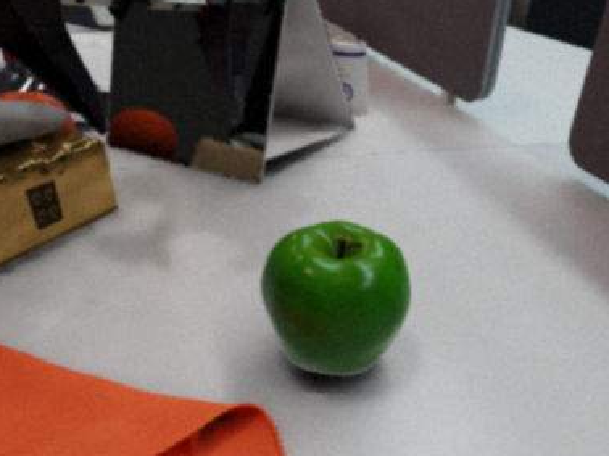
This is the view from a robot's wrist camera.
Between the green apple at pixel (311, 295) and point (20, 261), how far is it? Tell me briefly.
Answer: Around 25.0 centimetres, point to point.
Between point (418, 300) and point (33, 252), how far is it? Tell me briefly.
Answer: Around 28.0 centimetres, point to point.
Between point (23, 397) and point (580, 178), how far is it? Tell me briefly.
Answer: Around 54.9 centimetres, point to point.
